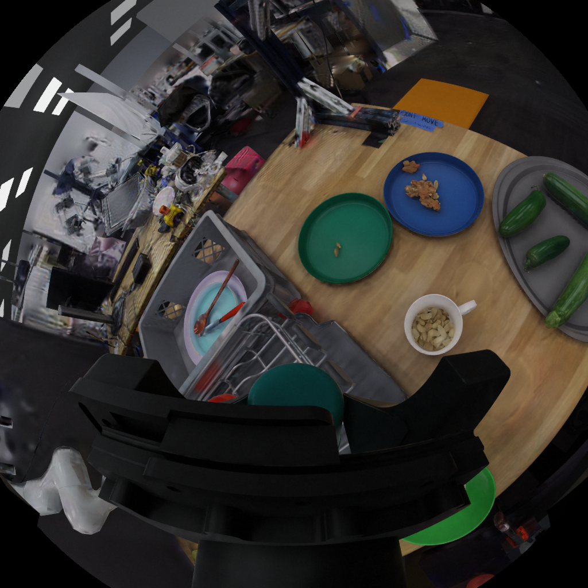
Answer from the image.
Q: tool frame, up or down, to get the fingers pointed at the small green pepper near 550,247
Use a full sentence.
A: In gripper coordinates, the vertical direction toward the small green pepper near 550,247 is up.
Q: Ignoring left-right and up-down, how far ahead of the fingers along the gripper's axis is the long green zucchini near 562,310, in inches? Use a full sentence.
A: Along the tool axis, the long green zucchini near 562,310 sits beyond the tool tip by 1.5in.
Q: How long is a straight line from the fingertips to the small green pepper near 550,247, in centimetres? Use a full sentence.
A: The distance separating the small green pepper near 550,247 from the fingertips is 40.2cm.
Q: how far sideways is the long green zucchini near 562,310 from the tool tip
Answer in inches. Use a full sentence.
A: The left/right gap between the gripper fingers and the long green zucchini near 562,310 measures 14.2in to the right.
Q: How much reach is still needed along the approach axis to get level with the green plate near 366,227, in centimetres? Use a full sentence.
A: The gripper's remaining advance to be level with the green plate near 366,227 is 31.7cm.
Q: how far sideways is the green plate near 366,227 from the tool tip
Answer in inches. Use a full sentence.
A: The lateral offset of the green plate near 366,227 from the gripper fingertips is 5.3in to the right.
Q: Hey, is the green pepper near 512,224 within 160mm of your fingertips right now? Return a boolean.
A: false
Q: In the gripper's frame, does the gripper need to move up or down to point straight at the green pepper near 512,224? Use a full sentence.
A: To aim directly at the green pepper near 512,224, the end effector must shift, in its own frame, up.
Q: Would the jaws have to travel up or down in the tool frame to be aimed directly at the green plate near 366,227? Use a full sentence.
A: In the gripper's own frame, the vertical direction toward the green plate near 366,227 is up.
